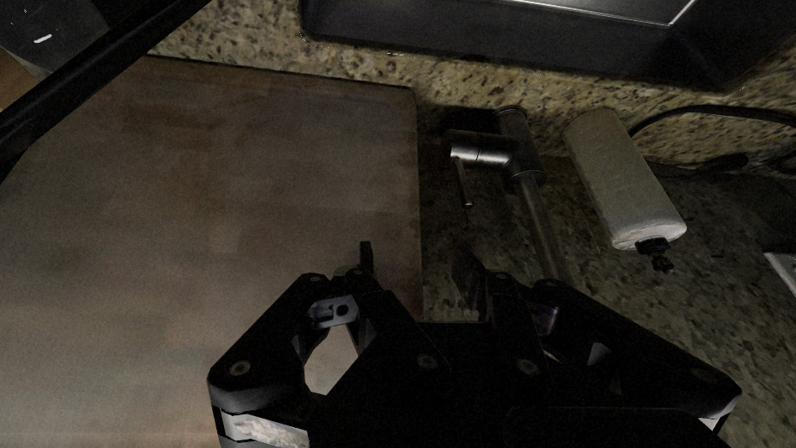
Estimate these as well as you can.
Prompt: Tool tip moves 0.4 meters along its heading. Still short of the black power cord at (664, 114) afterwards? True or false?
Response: false

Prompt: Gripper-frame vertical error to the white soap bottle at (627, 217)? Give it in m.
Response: 0.018 meters down

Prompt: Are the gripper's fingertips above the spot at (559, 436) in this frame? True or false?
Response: true

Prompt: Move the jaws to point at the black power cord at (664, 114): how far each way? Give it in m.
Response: 0.360 meters right; 0.086 meters up

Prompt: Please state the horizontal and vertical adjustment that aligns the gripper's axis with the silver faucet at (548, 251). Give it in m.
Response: 0.155 meters right; 0.044 meters down

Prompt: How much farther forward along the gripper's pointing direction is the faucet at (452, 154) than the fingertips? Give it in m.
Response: approx. 0.181 meters

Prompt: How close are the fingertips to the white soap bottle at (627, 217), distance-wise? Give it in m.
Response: approx. 0.279 meters

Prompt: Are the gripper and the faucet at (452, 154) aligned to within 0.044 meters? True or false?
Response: false

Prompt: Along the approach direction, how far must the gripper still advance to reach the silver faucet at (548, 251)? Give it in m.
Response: approx. 0.098 meters

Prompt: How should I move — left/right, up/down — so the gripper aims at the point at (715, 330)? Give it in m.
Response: 0.372 meters right; 0.148 meters down

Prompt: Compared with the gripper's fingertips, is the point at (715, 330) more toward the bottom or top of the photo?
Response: bottom

